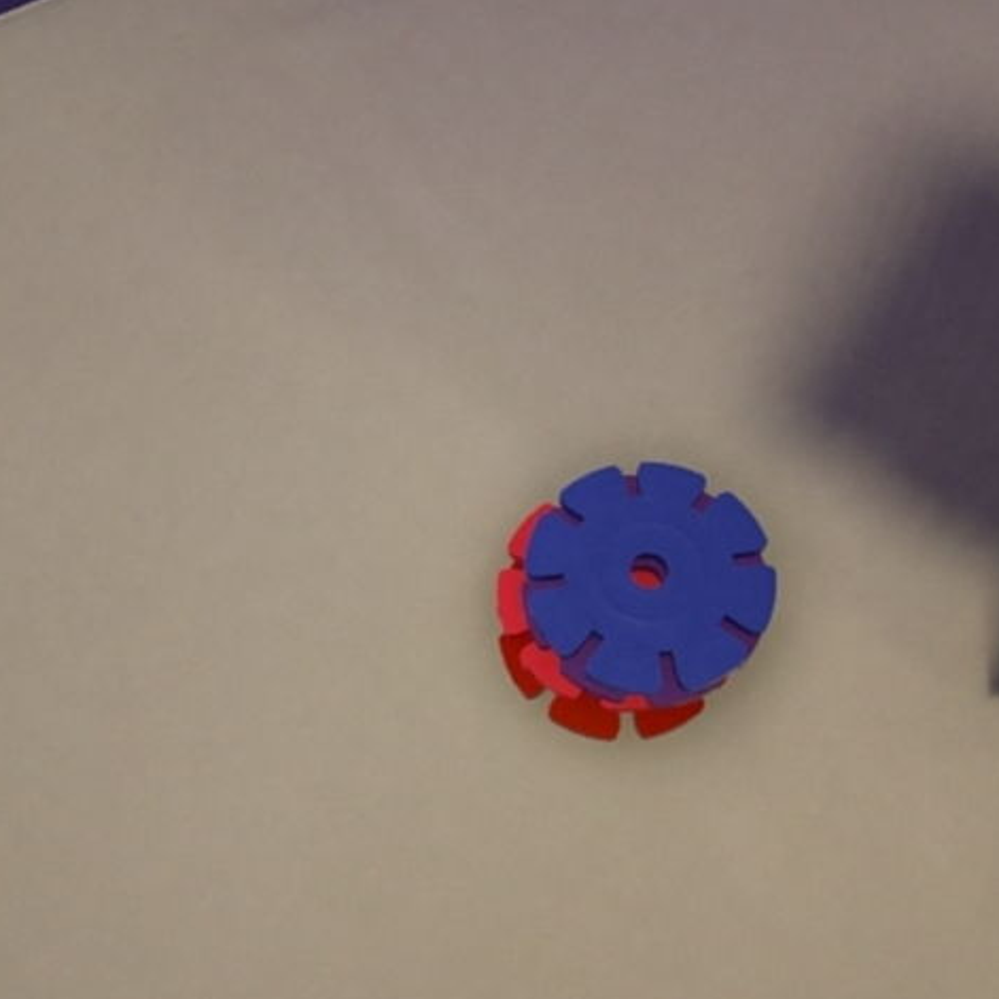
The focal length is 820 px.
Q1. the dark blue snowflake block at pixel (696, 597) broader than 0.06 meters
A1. No.

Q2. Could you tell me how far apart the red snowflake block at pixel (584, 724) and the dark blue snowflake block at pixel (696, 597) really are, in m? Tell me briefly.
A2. Around 0.022 meters.

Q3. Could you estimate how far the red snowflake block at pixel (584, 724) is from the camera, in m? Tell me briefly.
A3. About 0.105 meters from the camera.

